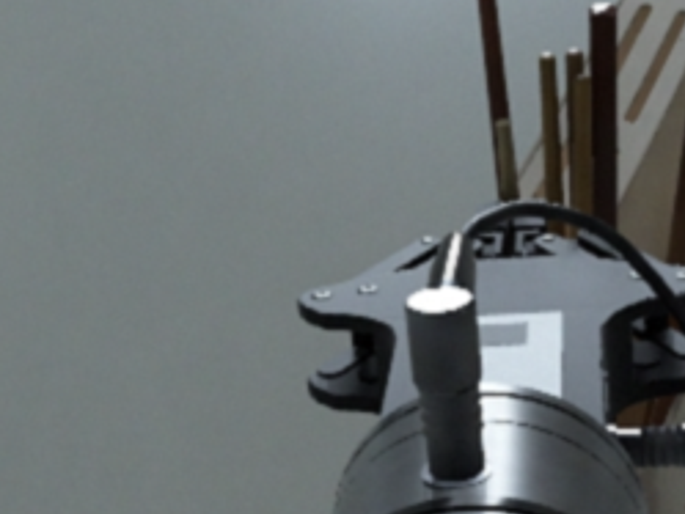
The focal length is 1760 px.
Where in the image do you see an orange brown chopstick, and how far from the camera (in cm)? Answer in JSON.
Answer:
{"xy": [678, 243], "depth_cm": 44.9}

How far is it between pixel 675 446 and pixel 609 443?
31 millimetres

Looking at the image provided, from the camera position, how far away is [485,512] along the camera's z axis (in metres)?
0.26

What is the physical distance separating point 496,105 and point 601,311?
97 mm

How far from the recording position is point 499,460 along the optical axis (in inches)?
10.78

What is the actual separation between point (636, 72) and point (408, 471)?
11.24 inches

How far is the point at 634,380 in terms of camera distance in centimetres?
37.2

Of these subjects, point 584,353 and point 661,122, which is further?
point 661,122

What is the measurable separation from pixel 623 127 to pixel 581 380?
0.664ft

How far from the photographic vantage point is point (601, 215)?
45.4 centimetres

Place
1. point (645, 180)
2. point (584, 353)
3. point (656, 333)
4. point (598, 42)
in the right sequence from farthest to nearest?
point (645, 180), point (598, 42), point (656, 333), point (584, 353)

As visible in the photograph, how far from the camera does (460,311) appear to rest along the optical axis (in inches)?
10.12

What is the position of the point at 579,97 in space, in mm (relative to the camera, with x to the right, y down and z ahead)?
(58, -39, 428)

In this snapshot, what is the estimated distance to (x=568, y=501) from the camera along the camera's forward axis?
267 millimetres

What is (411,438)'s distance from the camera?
0.29 m

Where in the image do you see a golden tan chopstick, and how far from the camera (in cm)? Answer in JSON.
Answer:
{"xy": [579, 182], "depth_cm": 44.4}

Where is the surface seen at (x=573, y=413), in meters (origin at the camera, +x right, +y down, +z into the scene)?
(0.039, 0.027, 0.297)

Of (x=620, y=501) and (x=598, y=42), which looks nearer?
(x=620, y=501)

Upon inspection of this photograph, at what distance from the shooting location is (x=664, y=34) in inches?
21.41
